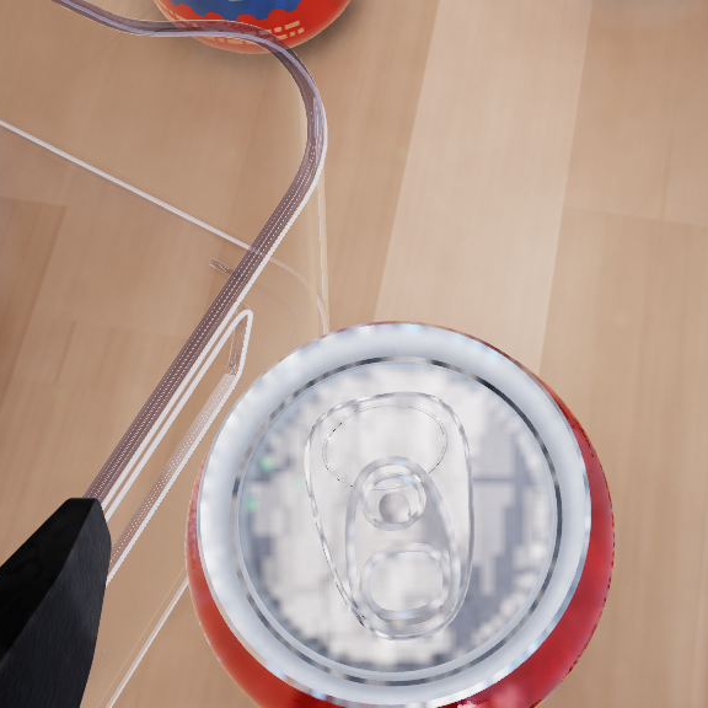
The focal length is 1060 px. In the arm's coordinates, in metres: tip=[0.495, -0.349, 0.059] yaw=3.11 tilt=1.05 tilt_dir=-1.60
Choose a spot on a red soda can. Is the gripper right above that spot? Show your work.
Red soda can: pixel (444, 514)
Spot straight below the gripper: (417, 536)
Error right in the image: about 0.004 m
Error up in the image: about 0.003 m
Image right, in the arm's axes = (cos(yaw), sin(yaw)) = (cos(3.11), sin(3.11)) = (-1.000, 0.032)
Image up, in the arm's axes = (-sin(yaw), cos(yaw)) = (-0.032, -1.000)
Move = error right * image right + error up * image up = 0.004 * (-1.000, 0.032) + 0.003 * (-0.032, -1.000) = (-0.004, -0.003) m
Goal = tip + move = (0.495, -0.349) + (-0.004, -0.003) = (0.491, -0.352) m
Length of the move = sqrt((-0.004)^2 + (-0.003)^2) = 0.005 m
Lined up (within 0.02 m)? 0.005 < 0.02, so yes
